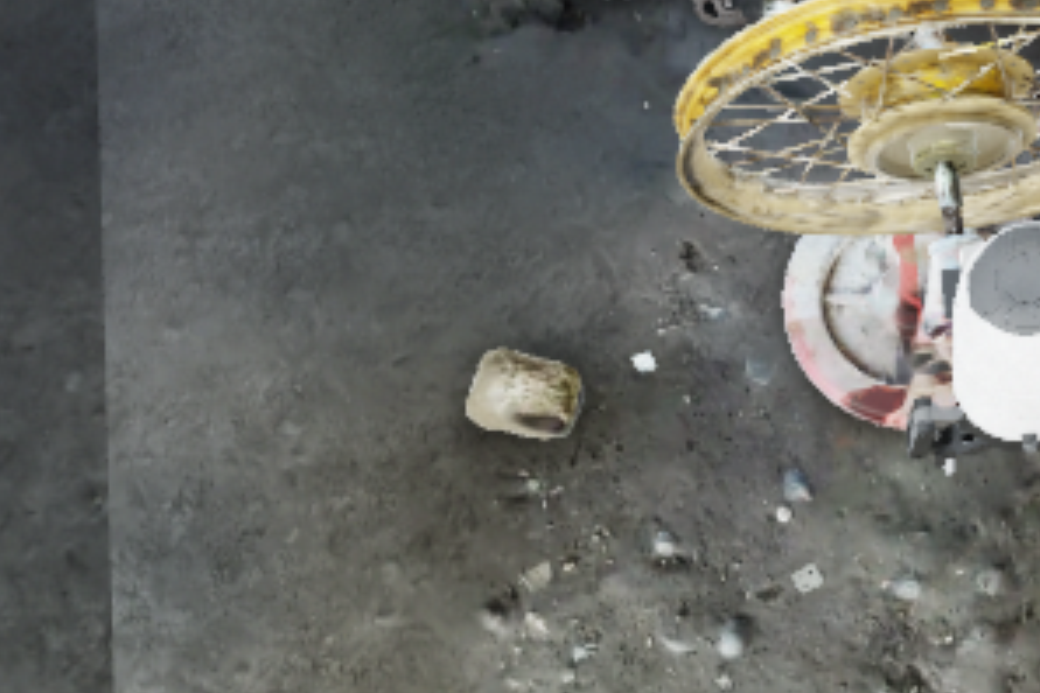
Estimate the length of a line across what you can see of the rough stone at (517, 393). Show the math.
True size: about 9.1 cm
Opposite edges: (472, 382), (580, 409)
Size in pixels = sqrt((580 - 472)^2 + (409 - 382)^2) = 111 px
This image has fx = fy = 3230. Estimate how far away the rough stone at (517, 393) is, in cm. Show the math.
Distance = focal length * true size / size in pixels = 3230 * 9.1 / 111 = 264.8 cm
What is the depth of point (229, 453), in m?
2.679
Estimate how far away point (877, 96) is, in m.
2.242
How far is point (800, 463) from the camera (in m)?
2.607
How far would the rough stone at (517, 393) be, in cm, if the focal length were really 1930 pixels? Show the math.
Distance = focal length * true size / size in pixels = 1930 * 9.1 / 111 = 158.2 cm
